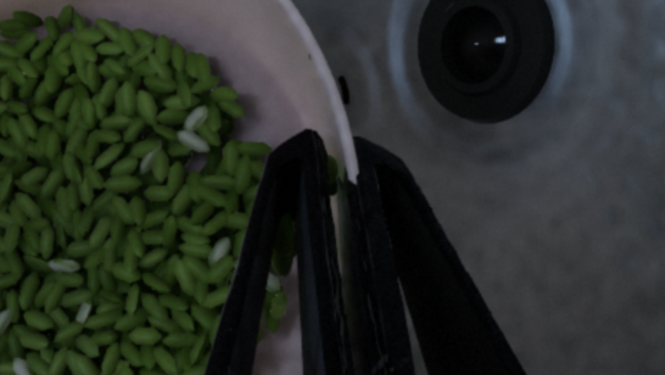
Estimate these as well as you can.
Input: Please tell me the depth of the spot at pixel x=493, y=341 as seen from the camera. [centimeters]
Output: 8.5 centimeters
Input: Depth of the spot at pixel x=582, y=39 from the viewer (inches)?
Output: 6.8 inches
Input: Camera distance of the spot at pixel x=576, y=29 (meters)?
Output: 0.173 meters
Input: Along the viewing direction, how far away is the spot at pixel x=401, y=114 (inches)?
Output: 8.1 inches
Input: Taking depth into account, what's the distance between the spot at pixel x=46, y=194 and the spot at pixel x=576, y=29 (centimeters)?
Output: 11.1 centimeters
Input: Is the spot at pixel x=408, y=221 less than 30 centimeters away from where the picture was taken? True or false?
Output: true
